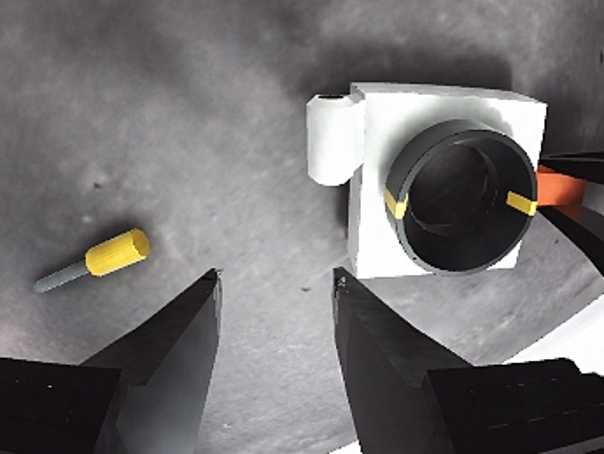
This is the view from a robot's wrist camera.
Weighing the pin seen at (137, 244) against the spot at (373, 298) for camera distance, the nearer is the spot at (373, 298).
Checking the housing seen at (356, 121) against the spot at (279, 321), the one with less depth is the housing seen at (356, 121).
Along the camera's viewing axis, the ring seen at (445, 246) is 6.7 inches out.
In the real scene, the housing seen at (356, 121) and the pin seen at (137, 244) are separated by 4.6 inches, point to point.
